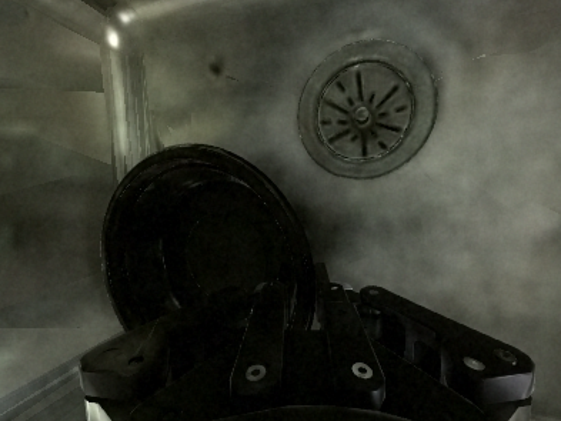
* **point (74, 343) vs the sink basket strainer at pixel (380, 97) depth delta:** 0.043 m
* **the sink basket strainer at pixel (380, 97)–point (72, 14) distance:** 0.291 m
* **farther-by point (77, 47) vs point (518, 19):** 0.094 m
